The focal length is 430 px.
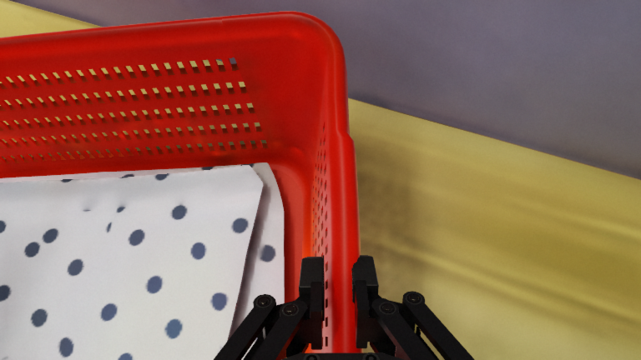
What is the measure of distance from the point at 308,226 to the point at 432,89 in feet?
0.383

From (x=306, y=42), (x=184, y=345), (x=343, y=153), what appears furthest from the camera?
(x=184, y=345)

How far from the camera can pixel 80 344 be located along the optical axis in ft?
0.819

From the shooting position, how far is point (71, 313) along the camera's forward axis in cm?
25.7

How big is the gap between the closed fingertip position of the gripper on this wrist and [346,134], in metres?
0.053

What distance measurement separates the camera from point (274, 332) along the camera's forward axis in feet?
0.441

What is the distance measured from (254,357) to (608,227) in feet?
0.763

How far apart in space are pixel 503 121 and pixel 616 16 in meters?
0.102

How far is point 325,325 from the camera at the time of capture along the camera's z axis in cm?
18.0

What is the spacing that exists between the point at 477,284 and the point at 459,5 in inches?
6.15

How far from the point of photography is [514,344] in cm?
24.3

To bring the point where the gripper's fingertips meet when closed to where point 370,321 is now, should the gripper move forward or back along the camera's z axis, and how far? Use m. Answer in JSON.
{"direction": "back", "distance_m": 0.032}

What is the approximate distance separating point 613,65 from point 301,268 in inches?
6.70

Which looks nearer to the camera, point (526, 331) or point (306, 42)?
point (306, 42)

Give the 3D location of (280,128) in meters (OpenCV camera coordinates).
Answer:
(-0.025, -0.032, 0.271)

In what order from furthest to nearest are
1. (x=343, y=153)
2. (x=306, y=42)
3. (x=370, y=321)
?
(x=306, y=42) → (x=343, y=153) → (x=370, y=321)

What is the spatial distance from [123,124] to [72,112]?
0.030 m

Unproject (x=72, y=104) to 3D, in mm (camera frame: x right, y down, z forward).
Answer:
(-149, -45, 261)

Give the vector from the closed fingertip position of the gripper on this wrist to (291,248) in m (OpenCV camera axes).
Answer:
(-0.025, 0.010, 0.100)

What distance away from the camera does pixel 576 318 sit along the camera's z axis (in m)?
0.244

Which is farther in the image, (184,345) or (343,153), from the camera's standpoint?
(184,345)

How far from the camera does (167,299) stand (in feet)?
0.826

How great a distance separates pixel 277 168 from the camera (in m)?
0.297

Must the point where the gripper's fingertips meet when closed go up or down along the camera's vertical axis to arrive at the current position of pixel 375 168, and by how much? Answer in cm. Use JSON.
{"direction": "up", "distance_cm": 4.1}

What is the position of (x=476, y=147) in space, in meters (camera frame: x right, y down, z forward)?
(0.104, -0.022, 0.288)

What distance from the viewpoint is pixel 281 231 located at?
0.268 m

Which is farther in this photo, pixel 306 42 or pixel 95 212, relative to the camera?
pixel 95 212
